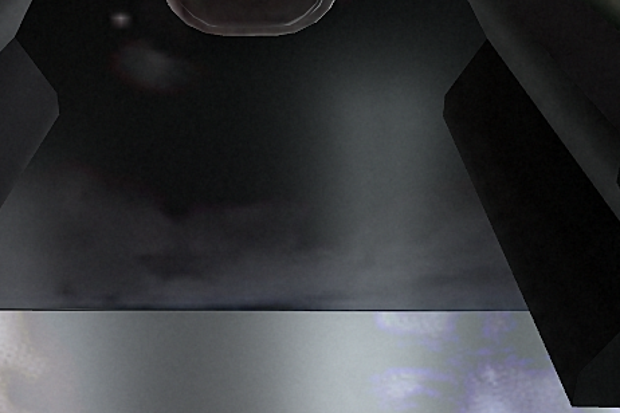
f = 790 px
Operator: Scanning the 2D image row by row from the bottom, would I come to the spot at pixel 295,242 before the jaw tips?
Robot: yes
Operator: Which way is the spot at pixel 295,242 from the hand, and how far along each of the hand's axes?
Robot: right by 0.008m; down by 0.079m; forward by 0.070m
